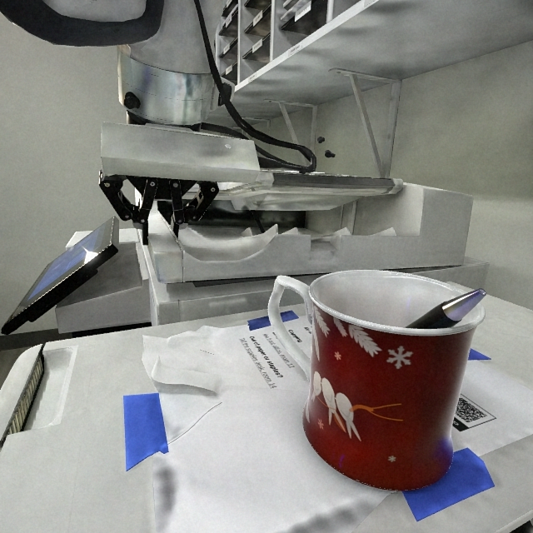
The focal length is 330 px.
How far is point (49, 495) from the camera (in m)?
0.168
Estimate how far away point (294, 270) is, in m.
0.420
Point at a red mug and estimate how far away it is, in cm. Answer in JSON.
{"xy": [400, 397], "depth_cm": 15.9}
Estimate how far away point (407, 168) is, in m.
0.822
